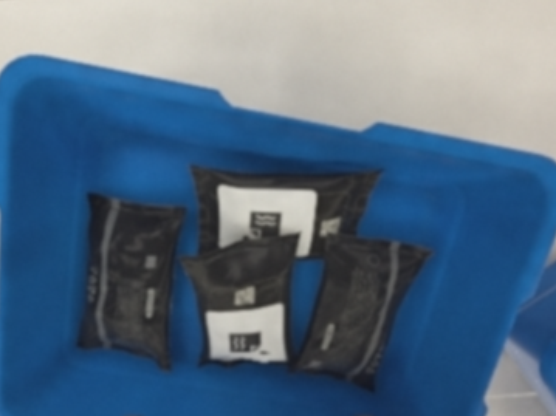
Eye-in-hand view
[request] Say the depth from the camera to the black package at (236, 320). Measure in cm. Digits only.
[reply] 17.3
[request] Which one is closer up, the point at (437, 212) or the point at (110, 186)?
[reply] point at (110, 186)
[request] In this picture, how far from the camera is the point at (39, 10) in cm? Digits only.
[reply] 16.9
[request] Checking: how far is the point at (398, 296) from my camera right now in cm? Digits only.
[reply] 20.4
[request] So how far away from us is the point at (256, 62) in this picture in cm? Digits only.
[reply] 19.8
